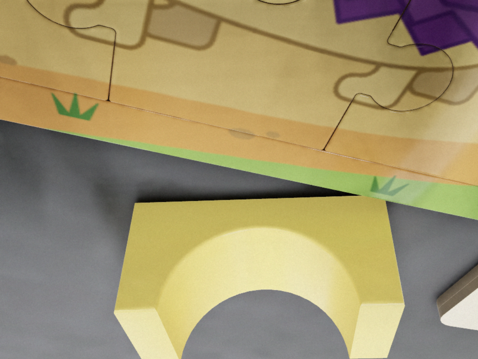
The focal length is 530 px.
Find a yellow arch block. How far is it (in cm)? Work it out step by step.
Pixel: (354, 247)
Endpoints: (119, 282), (399, 276)
Size in the image = sqrt((399 - 119)^2 + (282 - 276)^2) = 280 px
True size: about 5.7 cm
Distance from the camera = focal length * true size / size in the image = 530 * 5.7 / 280 = 10.8 cm
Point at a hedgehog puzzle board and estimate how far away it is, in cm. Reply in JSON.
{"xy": [257, 150], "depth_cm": 10.2}
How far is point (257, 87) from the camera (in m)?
0.090
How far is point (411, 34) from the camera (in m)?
0.082
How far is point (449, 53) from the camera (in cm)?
8.4
